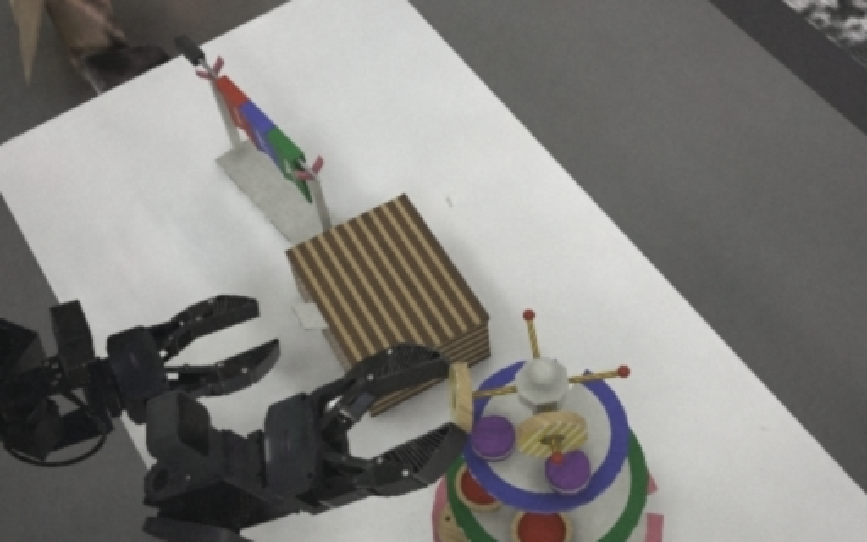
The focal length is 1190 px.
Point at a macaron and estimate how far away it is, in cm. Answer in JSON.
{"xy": [500, 441], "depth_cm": 97.2}
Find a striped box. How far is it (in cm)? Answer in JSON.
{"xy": [364, 292], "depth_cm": 129.4}
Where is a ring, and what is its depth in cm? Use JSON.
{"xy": [458, 405], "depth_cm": 90.4}
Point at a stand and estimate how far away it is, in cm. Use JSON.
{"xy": [535, 392], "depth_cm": 91.6}
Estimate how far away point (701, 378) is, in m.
1.29
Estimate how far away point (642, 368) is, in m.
1.30
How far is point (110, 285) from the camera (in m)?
1.43
